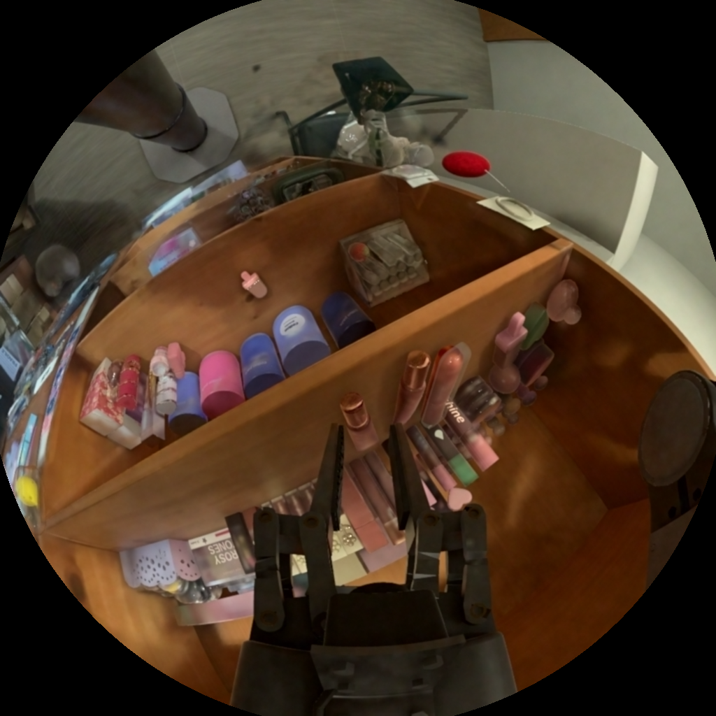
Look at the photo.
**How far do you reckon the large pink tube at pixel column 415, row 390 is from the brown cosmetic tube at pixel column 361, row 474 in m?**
Roughly 0.138 meters in a straight line.

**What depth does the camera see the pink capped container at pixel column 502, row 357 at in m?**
It's about 0.240 meters away.

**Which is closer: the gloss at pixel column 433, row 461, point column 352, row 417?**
Closer: point column 352, row 417

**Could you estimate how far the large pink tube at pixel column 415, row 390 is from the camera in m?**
0.178 meters from the camera.

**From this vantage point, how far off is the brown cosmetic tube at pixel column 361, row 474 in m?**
Approximately 0.260 meters.

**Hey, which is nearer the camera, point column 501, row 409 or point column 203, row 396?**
Point column 501, row 409, it seems.

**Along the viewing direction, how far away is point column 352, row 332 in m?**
0.497 meters, roughly.

